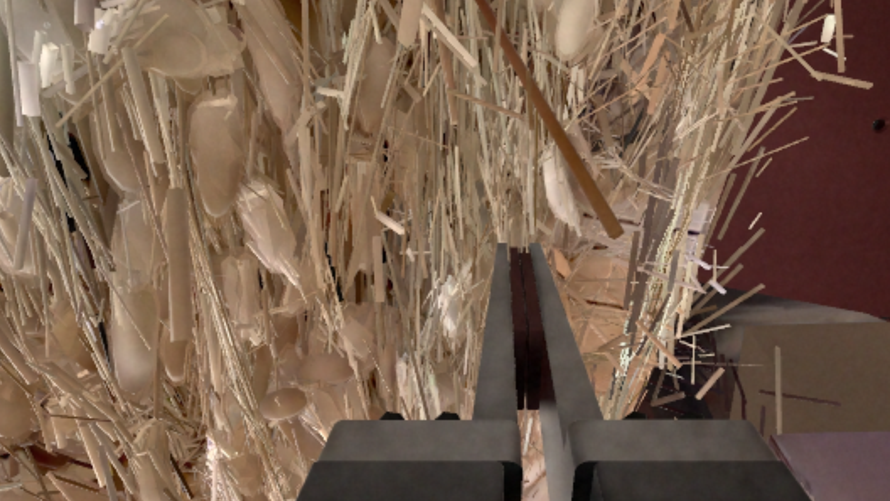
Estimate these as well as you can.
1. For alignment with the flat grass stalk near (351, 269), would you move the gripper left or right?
Left.
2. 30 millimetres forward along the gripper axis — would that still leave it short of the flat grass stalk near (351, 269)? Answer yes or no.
No.
